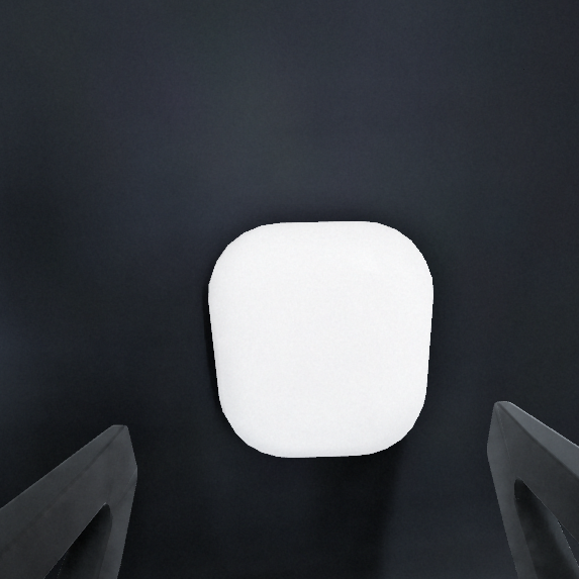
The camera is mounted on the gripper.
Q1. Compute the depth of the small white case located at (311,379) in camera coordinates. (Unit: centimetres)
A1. About 12.5 centimetres.

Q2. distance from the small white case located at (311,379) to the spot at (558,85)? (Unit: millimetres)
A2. They're about 85 millimetres apart.

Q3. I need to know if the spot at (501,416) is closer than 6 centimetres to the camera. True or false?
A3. False

